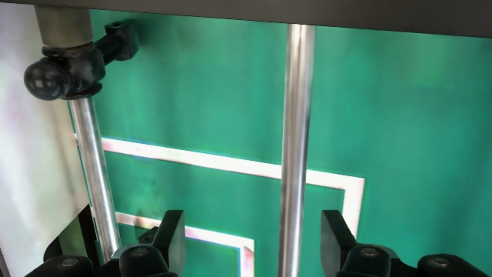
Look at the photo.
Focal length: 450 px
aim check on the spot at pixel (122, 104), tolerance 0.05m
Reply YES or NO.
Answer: NO
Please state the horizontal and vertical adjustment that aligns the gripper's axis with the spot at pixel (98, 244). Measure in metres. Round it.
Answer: 0.16m left, 0.14m down
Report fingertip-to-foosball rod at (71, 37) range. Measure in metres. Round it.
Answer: around 0.17m
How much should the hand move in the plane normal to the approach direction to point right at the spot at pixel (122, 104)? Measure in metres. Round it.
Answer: 0.11m left, 0.02m up
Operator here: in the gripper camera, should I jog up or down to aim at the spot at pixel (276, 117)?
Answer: up
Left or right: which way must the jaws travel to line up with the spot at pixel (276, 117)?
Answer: right
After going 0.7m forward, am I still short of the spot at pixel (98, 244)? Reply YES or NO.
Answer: NO
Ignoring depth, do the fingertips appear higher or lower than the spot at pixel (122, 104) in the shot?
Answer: lower
